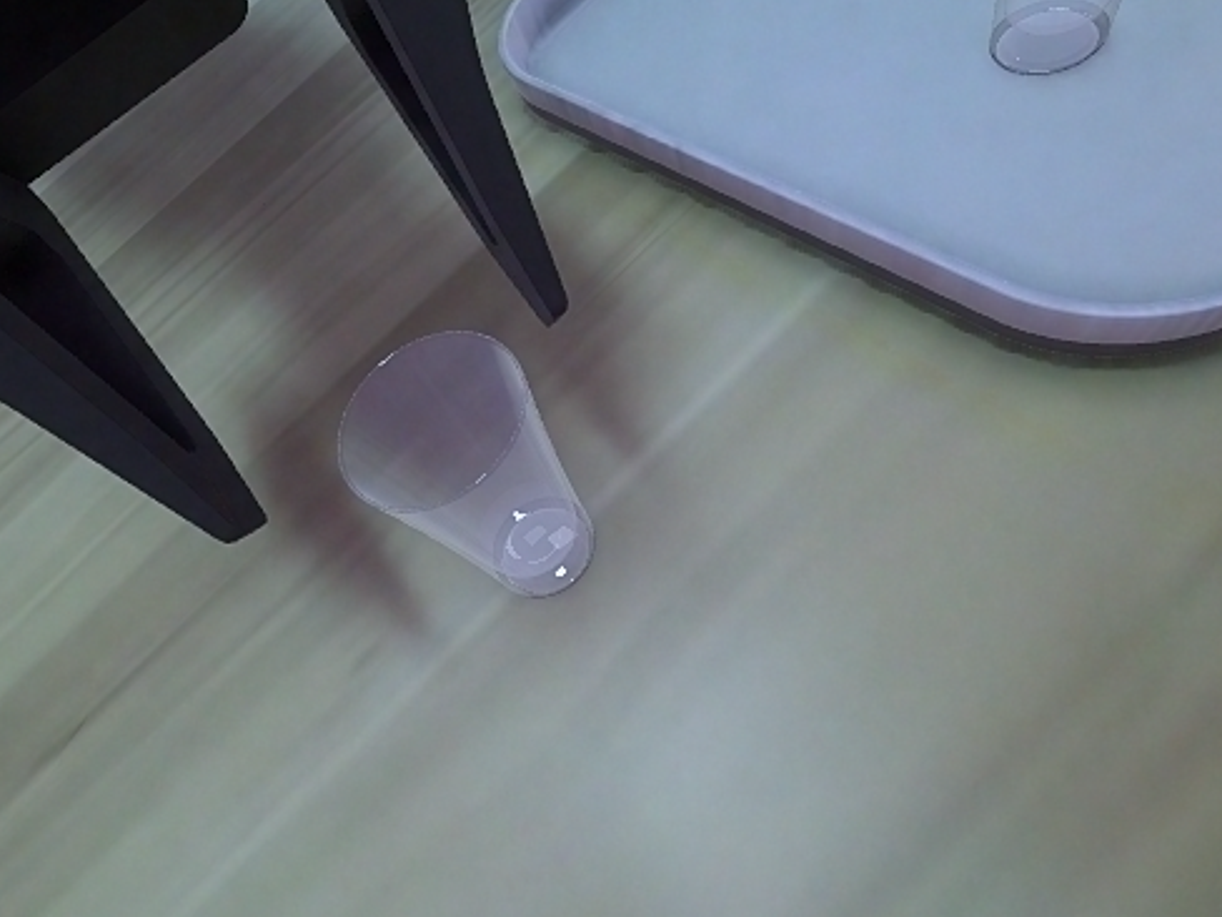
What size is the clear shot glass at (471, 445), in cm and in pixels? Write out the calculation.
Actual size ≈ 4.9 cm
Opposite edges: (364, 381), (585, 514)
Apparent size = √((585 − 364)² + (514 − 381)²) = 258 px
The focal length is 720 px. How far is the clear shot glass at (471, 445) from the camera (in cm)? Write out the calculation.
Distance = focal length × actual size ÷ apparent size = 720 × 4.9 ÷ 258 = 13.7 cm
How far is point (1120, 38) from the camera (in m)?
0.163
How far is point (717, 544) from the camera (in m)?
0.148
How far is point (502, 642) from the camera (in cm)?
15.5
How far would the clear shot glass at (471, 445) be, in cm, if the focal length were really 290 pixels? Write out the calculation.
Distance = focal length × actual size ÷ apparent size = 290 × 4.9 ÷ 258 = 5.5 cm
